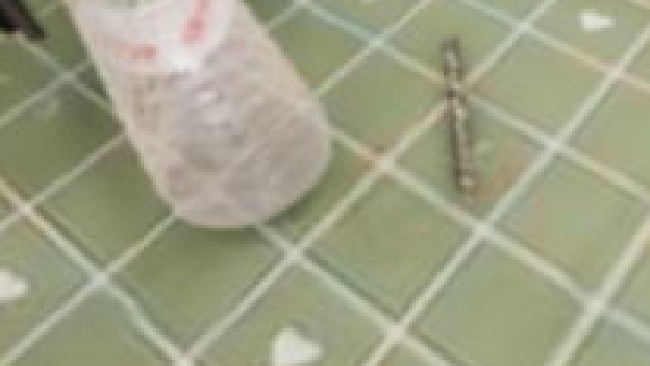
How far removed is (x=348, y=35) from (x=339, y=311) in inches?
5.28

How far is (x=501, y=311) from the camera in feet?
0.624

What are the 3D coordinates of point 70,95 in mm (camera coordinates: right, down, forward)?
(-105, -38, 285)

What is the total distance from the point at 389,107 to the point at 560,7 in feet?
0.329

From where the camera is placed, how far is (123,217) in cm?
24.2

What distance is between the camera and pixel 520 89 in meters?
0.241

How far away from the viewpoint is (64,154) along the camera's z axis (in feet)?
0.871

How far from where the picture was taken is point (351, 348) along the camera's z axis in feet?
0.639

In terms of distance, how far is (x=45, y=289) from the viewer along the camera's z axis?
9.10 inches

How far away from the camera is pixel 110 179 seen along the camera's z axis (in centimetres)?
25.4

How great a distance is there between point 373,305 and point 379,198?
0.140 ft

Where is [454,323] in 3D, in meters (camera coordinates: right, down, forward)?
(0.045, 0.047, 0.192)

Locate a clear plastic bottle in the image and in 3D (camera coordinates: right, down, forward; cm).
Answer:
(148, 20), at (-5.3, -5.3, 20.8)

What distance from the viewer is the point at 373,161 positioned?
0.235m
